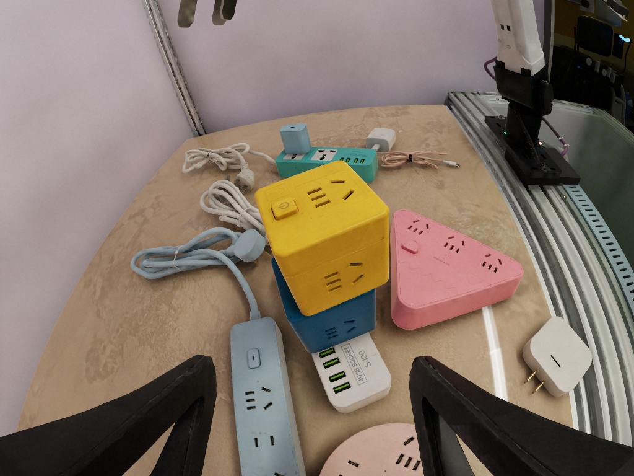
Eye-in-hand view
> At what distance from the camera does the blue cube adapter at (x=356, y=320) appear in millimetres? Format: JSON
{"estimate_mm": 187}
> how far away is point (x=234, y=53) from the camera in this shot
[millimetres] Format: JSON
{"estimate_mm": 598}
> Estimate how far from the lens the white charger plug at (x=548, y=350) is. [millimetres] Format: JSON
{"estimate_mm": 165}
> The blue cube adapter at (x=356, y=320) from the yellow cube socket adapter at (x=308, y=243), distance in millimetres? Format: JSON
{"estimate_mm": 90}
> What is the distance between the camera and the light blue power strip cord at (x=249, y=296) in millimetres? Format: JSON
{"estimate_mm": 274}
